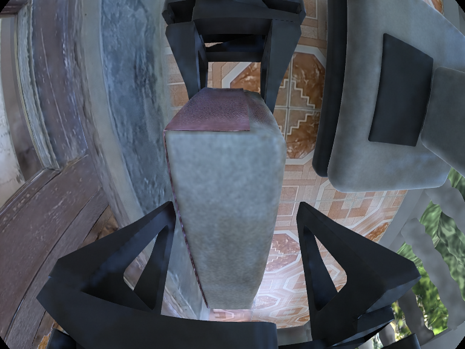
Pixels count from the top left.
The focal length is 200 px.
Can you estimate how wide the grey block actually is?
Answer: 4.6 cm
The grey block is how far from the camera?
Answer: About 6.5 cm from the camera.
